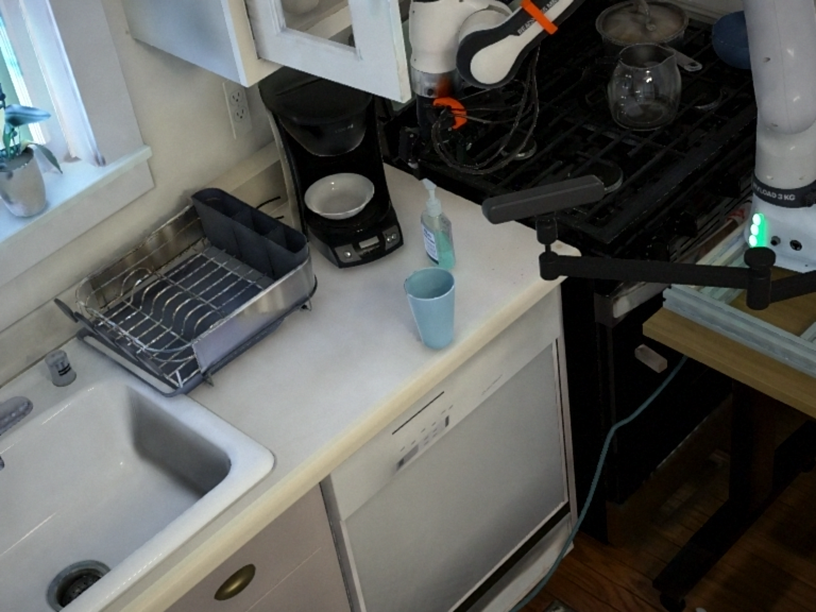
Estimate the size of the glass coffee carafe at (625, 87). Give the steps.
Real span ≈ 20.7 cm
Edges: (578, 87), (681, 87)
Apparent span = 681 - 578 = 103 px
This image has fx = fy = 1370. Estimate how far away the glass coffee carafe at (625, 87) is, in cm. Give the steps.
Depth = focal length * real span / apparent span = 1370 * 20.7 / 103 = 275.3 cm
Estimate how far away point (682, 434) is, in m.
3.114
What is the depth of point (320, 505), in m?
2.349
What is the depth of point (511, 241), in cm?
261.5
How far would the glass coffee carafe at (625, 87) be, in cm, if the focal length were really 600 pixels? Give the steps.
Depth = focal length * real span / apparent span = 600 * 20.7 / 103 = 120.6 cm
